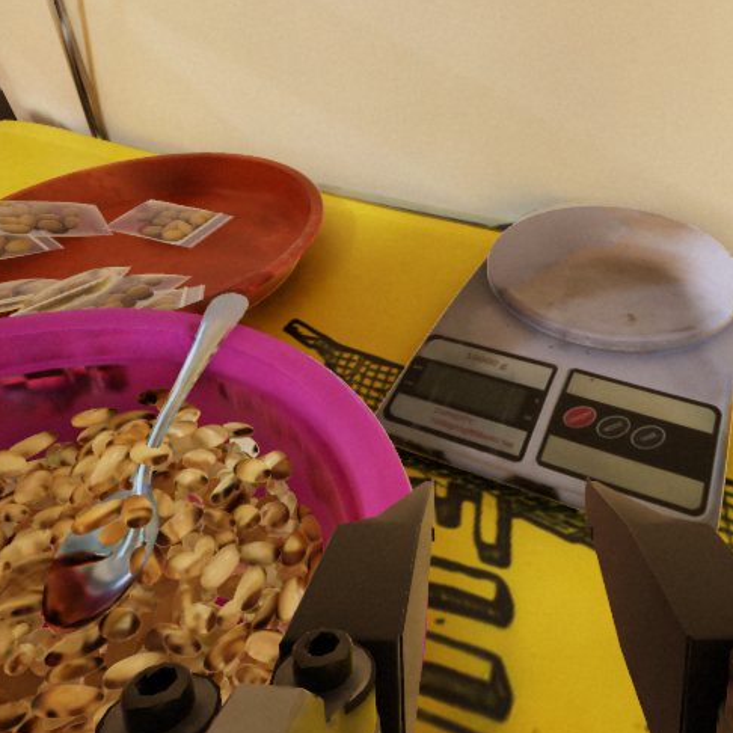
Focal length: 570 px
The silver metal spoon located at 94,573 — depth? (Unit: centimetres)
20.0
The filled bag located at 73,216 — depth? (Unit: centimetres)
46.4
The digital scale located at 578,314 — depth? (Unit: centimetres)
28.5
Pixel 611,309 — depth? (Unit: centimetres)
28.5
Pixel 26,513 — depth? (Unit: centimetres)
22.8
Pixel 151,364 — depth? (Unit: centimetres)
25.3
